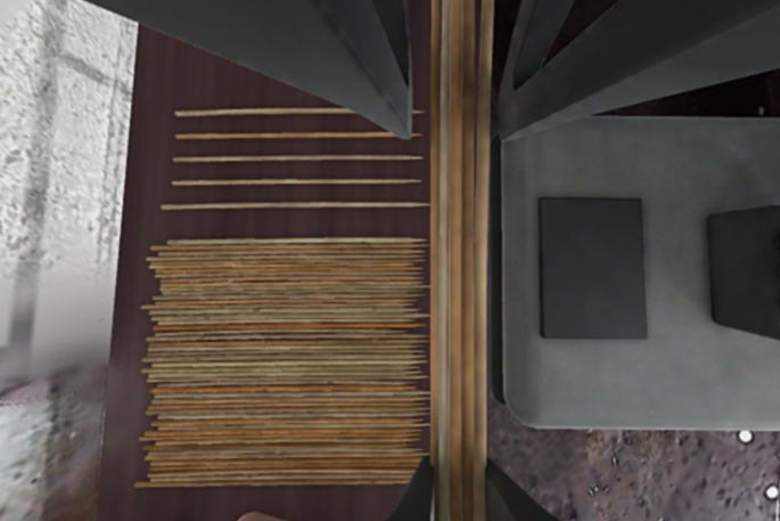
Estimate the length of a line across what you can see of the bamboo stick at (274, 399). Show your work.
True span ~ 22.6 cm
Endpoints: (152, 401), (425, 397)
Span in pixels = sqrt((425 - 152)**2 + (401 - 397)**2) = 273 px
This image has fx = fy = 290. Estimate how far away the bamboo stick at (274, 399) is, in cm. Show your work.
Depth = focal length * true span / span in pixels = 290 * 22.6 / 273 = 24.0 cm
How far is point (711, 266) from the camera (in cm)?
40.9
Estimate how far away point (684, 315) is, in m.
0.411
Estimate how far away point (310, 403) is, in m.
0.242
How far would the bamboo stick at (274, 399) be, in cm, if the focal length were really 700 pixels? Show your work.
Depth = focal length * true span / span in pixels = 700 * 22.6 / 273 = 57.9 cm
